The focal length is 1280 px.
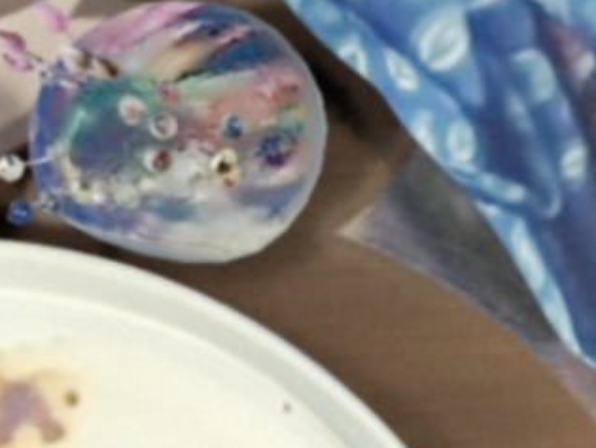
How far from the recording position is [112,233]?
12.40 inches

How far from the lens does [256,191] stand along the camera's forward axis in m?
0.310

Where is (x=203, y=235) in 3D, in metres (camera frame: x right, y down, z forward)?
(-0.022, 0.003, 0.311)

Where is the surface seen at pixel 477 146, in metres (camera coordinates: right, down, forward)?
(0.041, -0.018, 0.294)

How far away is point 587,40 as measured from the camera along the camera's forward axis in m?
0.278

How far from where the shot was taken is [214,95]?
12.17 inches

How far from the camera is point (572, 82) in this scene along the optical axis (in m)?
0.282

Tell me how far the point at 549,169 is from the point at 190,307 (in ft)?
0.285

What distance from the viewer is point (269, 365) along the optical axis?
291 mm

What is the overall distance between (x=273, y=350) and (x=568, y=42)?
9.4 centimetres

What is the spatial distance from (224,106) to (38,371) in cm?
7.6

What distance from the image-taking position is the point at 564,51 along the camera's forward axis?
283mm

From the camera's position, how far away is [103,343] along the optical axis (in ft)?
1.013

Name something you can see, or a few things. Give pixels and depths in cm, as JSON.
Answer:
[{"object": "multicoloured rounded trinket", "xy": [197, 103], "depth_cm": 30.8}, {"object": "blue patterned fabric", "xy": [574, 51], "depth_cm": 28.0}]
